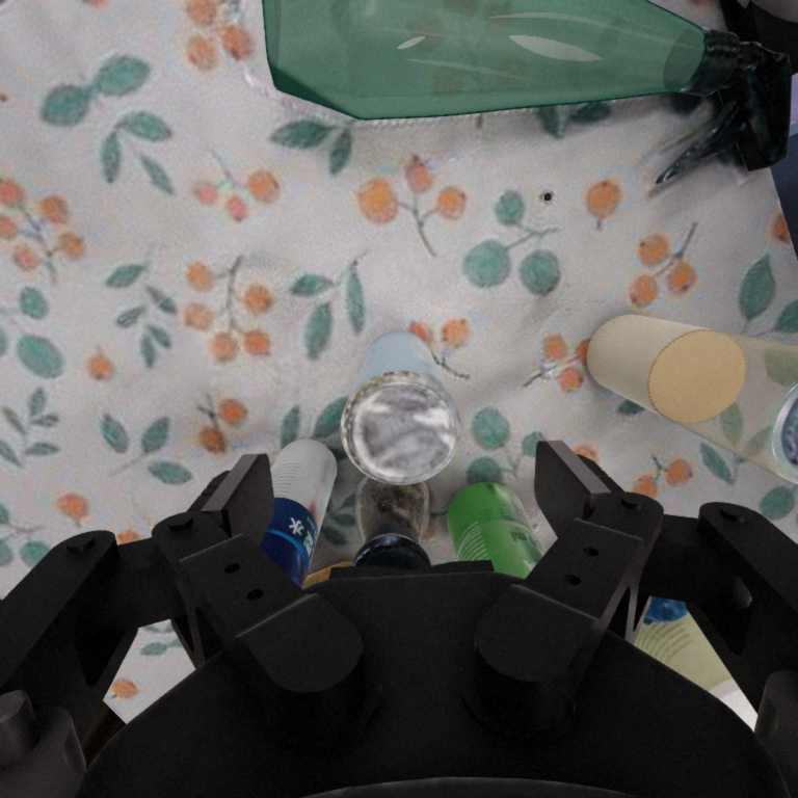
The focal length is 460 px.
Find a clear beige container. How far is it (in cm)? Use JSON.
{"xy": [657, 362], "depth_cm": 25.7}
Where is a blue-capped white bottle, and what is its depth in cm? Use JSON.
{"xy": [295, 489], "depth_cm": 28.4}
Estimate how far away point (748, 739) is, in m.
0.054
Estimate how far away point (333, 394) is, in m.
0.354
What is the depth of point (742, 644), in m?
0.089
